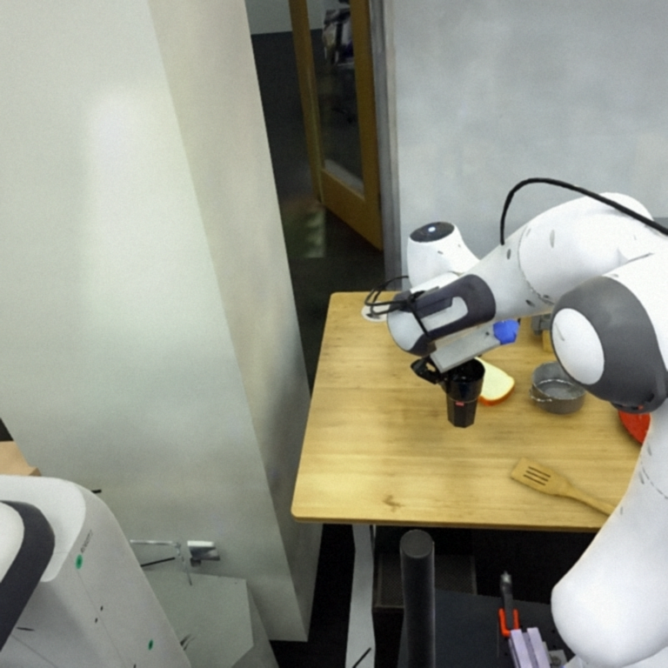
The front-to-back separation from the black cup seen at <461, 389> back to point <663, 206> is 0.60 meters.
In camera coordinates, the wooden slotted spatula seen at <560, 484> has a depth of 1.21 meters.
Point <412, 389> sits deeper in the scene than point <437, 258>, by 0.53 meters.
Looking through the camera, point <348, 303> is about 1.75 meters away.
